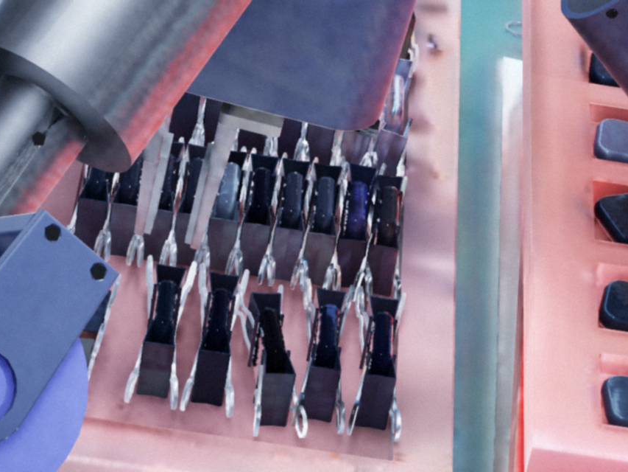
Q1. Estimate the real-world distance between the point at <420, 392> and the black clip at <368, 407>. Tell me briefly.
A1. About 0.03 m, straight-line.

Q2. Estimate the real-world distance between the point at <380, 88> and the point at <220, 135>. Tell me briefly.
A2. About 0.08 m, straight-line.

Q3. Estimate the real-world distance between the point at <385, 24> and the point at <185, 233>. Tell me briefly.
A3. About 0.25 m, straight-line.

